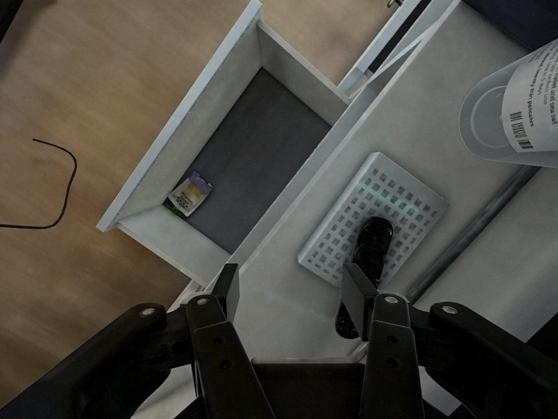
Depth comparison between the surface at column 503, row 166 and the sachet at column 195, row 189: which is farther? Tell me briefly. Looks like the sachet at column 195, row 189.
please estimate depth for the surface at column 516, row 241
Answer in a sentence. Its depth is about 0.272 m.
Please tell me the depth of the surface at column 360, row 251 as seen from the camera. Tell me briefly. 0.230 m from the camera.
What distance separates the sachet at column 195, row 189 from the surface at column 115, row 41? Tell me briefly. Estimated: 0.513 m.
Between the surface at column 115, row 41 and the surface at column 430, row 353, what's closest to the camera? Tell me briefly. Looks like the surface at column 430, row 353.
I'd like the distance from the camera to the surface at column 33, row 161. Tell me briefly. 0.814 m, roughly.
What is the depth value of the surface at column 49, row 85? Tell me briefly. Roughly 0.774 m.
